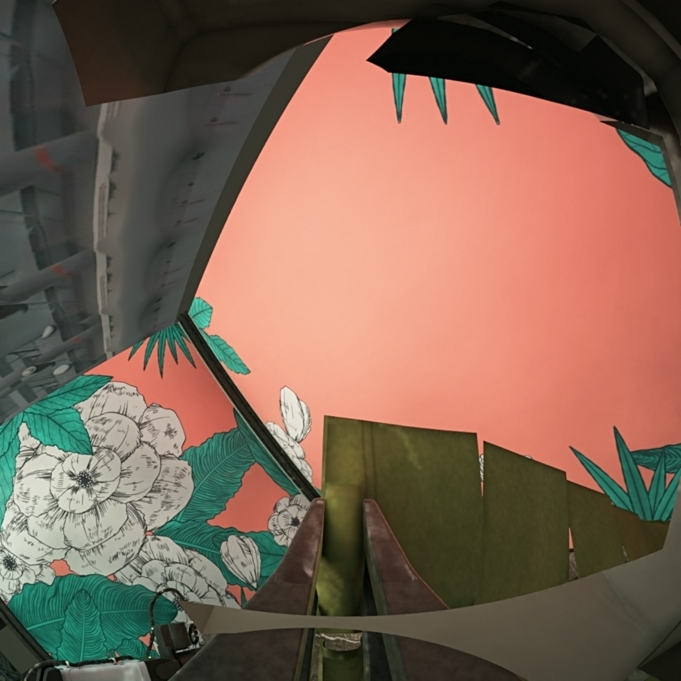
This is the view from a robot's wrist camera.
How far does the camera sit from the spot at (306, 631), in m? 0.048 m
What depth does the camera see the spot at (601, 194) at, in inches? 10.6 in
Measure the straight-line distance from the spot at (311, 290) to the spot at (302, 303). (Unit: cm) 4.1 cm
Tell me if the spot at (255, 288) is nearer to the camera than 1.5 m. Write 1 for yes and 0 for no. 1
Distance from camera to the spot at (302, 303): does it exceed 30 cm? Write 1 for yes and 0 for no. 1
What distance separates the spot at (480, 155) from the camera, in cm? 33.4 cm
